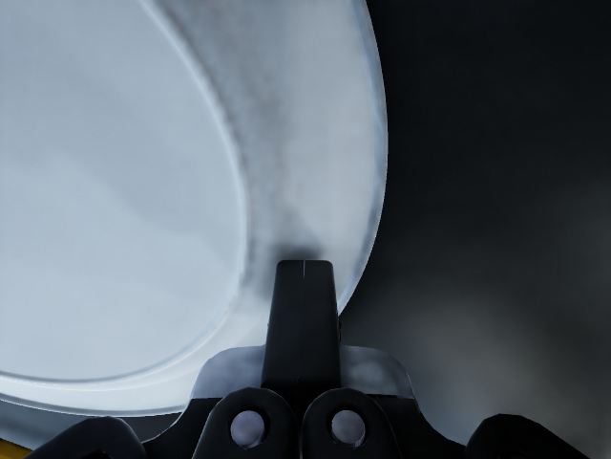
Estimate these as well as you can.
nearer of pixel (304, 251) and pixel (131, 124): pixel (131, 124)
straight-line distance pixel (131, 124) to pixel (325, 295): 54 mm
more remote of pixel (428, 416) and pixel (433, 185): pixel (428, 416)
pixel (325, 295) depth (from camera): 66 mm
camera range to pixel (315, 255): 84 mm
